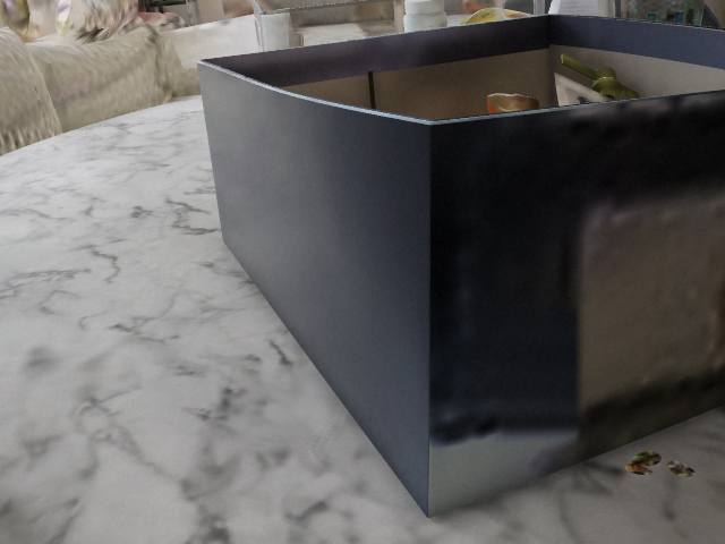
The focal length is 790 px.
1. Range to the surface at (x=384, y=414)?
About 0.303 m
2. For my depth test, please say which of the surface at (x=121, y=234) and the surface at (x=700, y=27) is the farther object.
The surface at (x=121, y=234)
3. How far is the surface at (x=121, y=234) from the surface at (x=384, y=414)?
About 0.336 m
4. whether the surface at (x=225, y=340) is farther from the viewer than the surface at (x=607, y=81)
No
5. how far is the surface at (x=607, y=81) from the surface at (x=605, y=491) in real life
About 0.302 m
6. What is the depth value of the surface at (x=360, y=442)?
About 0.326 m
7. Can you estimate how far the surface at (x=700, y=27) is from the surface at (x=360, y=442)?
About 0.335 m
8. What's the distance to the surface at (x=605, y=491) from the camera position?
About 0.287 m
